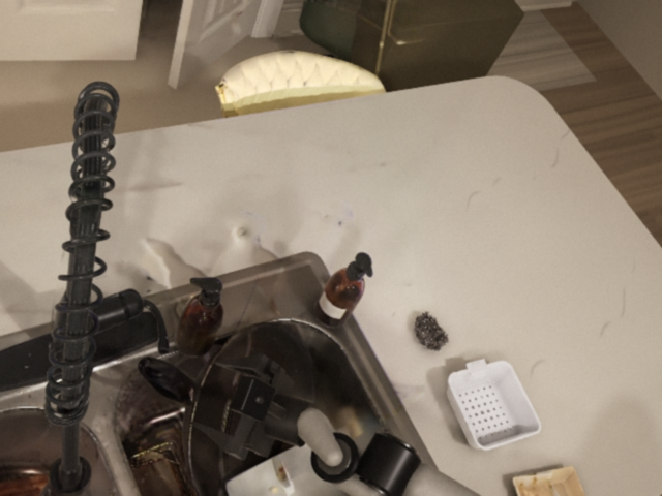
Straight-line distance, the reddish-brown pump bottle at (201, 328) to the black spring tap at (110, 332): 5.7 inches.
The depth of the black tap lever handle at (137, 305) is 38.9 inches.
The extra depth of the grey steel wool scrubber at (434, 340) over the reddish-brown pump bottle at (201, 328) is 7.8 inches.
